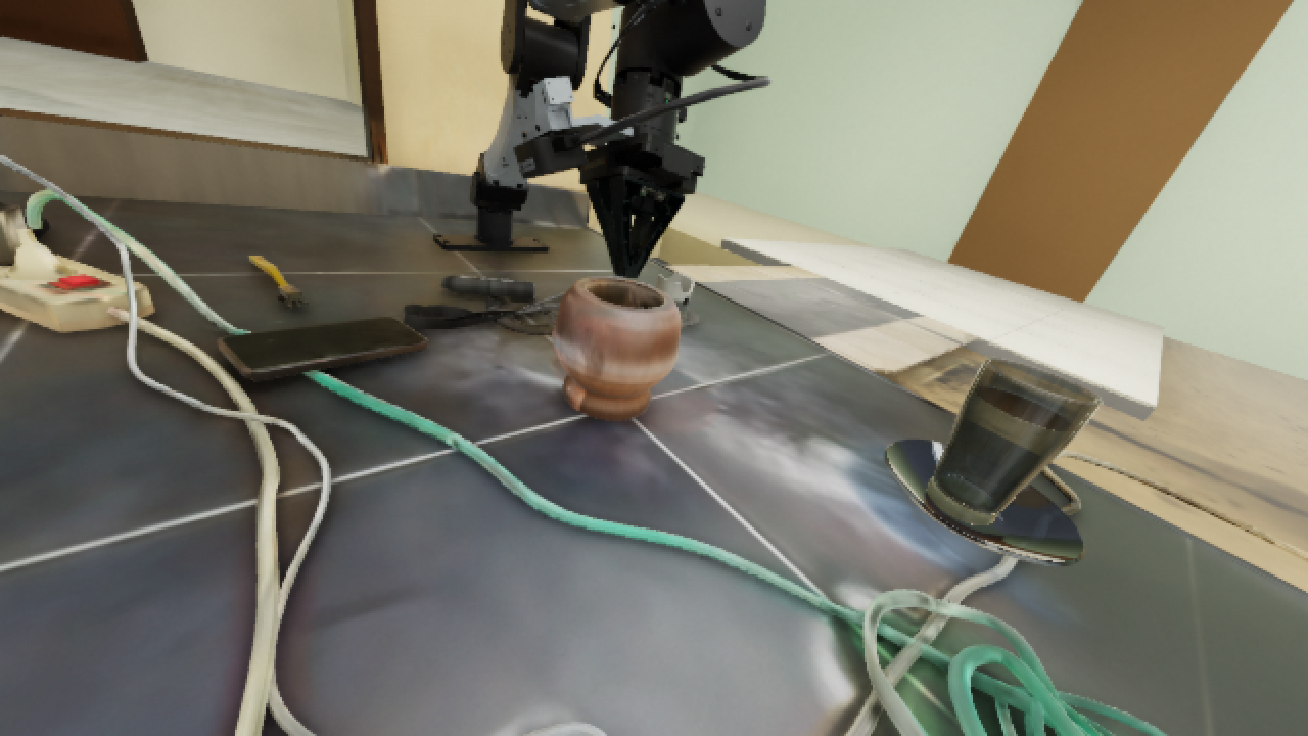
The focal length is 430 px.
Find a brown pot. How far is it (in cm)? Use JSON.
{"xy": [603, 364], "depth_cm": 34.9}
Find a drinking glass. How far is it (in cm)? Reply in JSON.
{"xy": [1047, 407], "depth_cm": 30.2}
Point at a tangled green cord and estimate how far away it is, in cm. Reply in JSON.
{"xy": [1043, 692], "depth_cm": 21.8}
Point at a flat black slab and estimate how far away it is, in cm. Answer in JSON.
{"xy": [260, 346], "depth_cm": 35.8}
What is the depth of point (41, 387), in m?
0.295
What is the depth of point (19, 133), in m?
0.566
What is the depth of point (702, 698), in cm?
20.9
